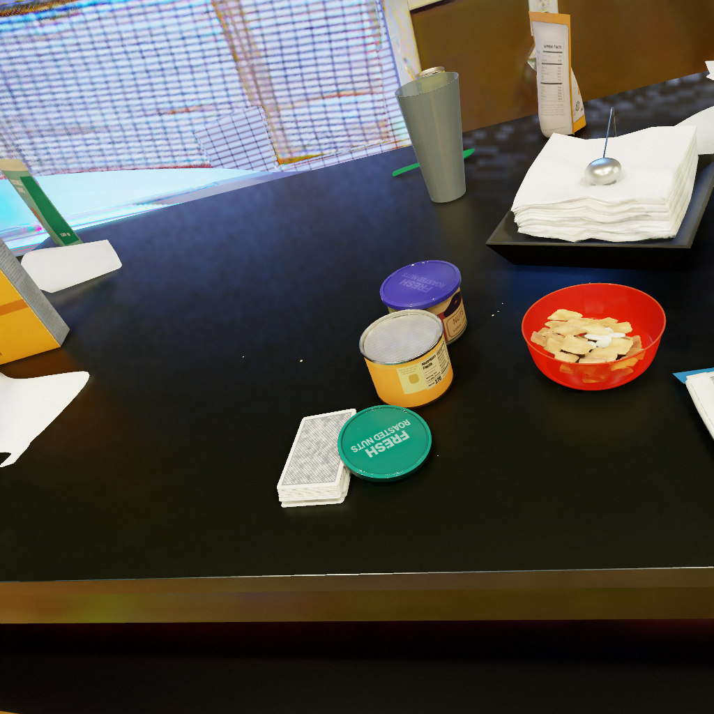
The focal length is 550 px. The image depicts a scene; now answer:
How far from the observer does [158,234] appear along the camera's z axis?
1179mm

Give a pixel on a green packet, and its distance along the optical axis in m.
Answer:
[47,209], 1.218 m

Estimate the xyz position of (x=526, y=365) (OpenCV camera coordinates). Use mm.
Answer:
(169, 9, 546)

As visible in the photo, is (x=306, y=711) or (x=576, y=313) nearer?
(x=576, y=313)

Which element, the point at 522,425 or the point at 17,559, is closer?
the point at 522,425

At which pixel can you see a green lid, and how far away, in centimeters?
(388, 445), 50.0 centimeters

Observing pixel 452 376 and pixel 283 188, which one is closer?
pixel 452 376

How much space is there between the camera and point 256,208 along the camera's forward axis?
1128 millimetres

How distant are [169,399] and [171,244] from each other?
52.8cm

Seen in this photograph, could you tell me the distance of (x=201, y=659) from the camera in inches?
28.30

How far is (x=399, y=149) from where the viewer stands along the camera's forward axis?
114.9 cm

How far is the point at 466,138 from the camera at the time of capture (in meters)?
1.085

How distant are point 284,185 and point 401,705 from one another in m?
0.975

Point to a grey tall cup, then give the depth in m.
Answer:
[431,95], 0.771 m

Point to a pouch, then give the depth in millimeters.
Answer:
[564,93], 891 millimeters

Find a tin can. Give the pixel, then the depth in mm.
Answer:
(414, 354), 515 mm

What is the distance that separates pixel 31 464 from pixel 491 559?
55.6 centimetres

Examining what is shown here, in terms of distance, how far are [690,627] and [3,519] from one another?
0.748 metres

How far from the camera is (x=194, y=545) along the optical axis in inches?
19.41

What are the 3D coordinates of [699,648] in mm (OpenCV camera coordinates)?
(354, 301, 569)

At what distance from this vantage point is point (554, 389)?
51.2 centimetres

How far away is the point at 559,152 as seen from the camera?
27.55 inches
